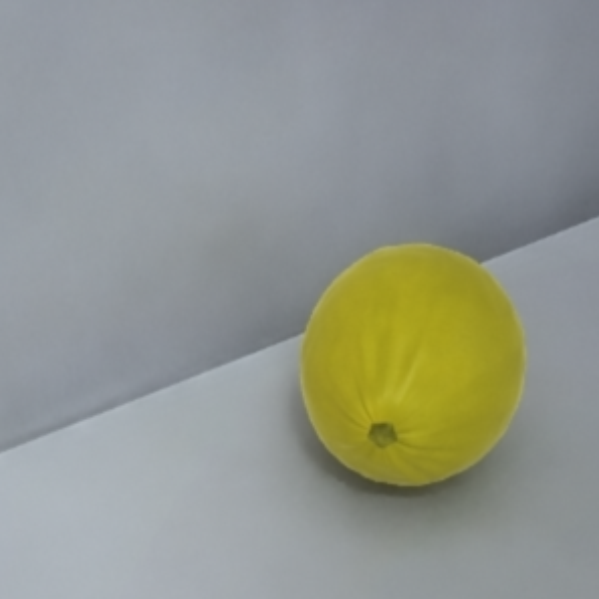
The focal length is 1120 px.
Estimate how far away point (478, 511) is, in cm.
31.6
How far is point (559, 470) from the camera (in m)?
0.330
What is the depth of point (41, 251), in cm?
35.5
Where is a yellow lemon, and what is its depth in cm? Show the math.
Location: (420, 323)
Endpoints: (413, 244), (413, 485)
Size in the image = 485 - 244 = 241 px
Actual size ≈ 6.8 cm
Distance from the camera = focal length × actual size / size in the image = 1120 × 6.8 / 241 = 31.6 cm
